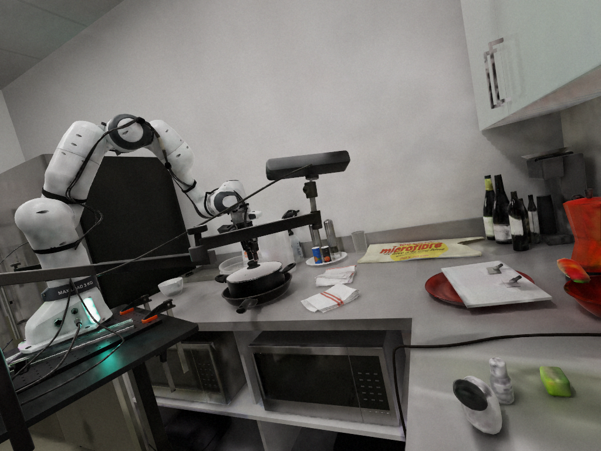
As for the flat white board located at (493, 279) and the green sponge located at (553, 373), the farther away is the flat white board.
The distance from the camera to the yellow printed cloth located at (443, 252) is 1.26 m.
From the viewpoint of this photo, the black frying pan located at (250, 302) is 1.06 m away.
